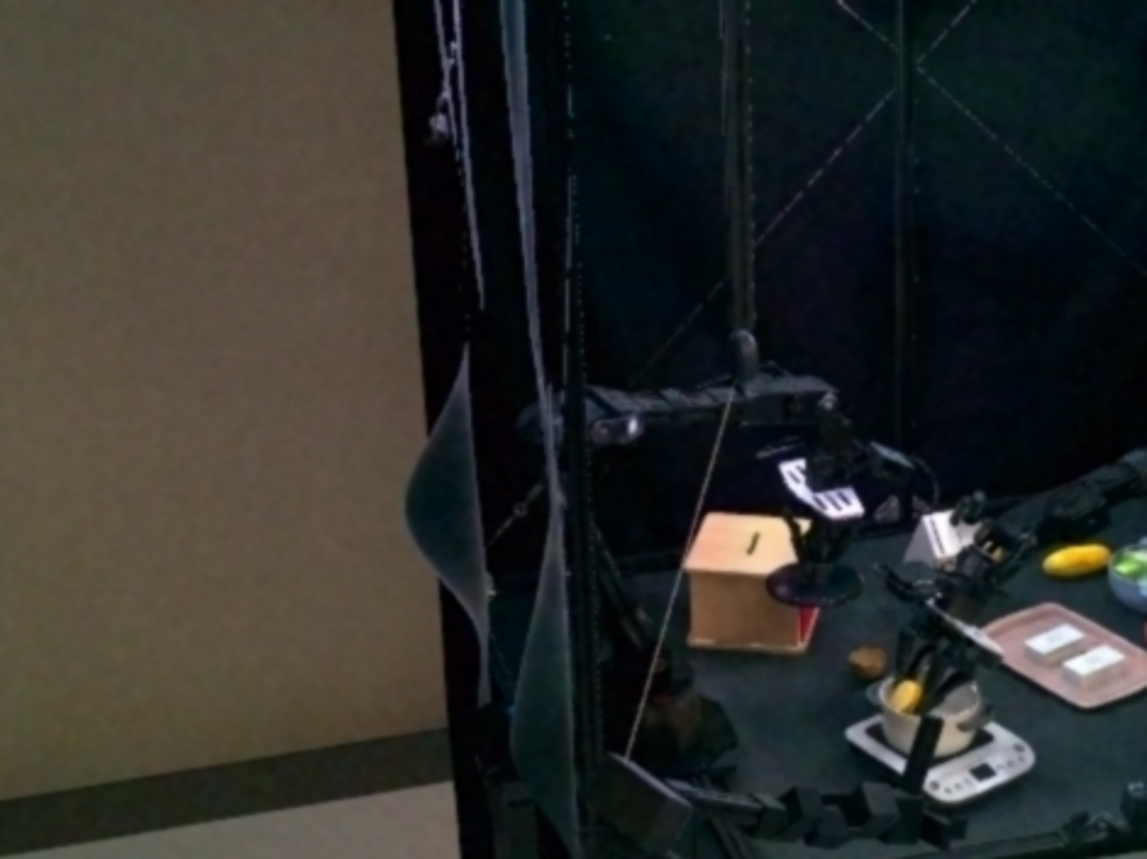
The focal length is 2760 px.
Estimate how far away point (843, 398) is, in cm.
359.1
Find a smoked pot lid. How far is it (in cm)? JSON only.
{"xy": [799, 586], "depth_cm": 321.9}
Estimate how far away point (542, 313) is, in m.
3.440
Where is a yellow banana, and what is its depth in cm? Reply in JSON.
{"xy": [1072, 555], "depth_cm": 352.4}
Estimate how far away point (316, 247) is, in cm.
414.0
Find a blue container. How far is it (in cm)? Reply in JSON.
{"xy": [1138, 596], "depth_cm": 341.4}
